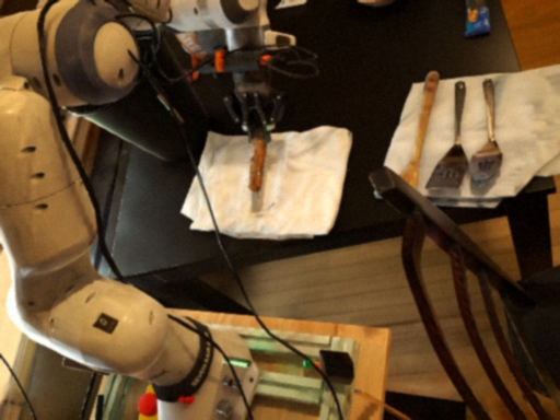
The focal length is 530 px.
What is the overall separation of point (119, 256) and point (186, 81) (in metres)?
0.438

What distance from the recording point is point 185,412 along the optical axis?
845 mm

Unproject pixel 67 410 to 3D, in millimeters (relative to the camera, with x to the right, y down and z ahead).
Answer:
(-699, 659, 1731)

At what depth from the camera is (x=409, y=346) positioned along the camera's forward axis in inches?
63.24

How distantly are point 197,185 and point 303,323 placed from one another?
0.443 m

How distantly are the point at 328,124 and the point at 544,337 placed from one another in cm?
61.6

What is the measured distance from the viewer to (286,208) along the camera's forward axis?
42.35 inches

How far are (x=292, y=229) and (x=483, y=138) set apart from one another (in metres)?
0.392

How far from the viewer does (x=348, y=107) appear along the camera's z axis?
114.2 cm

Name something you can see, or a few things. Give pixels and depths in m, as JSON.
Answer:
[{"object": "packaged snack stick", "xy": [258, 168], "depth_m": 1.051}, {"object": "dark chair", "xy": [535, 303], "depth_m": 1.071}, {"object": "blue snack bar", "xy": [477, 13], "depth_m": 1.080}, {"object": "slotted spatula", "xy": [451, 160], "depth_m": 0.957}, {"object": "wooden spoon", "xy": [422, 125], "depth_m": 1.009}]

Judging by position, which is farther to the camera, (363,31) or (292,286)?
(292,286)

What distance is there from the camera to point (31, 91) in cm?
57.7

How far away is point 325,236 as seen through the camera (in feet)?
3.375

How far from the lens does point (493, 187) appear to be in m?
0.894

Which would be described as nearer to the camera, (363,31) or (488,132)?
(488,132)

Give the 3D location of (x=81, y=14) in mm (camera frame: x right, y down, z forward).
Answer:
(-207, -204, 550)

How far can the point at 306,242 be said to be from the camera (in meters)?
1.050

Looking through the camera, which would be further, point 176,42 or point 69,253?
point 176,42
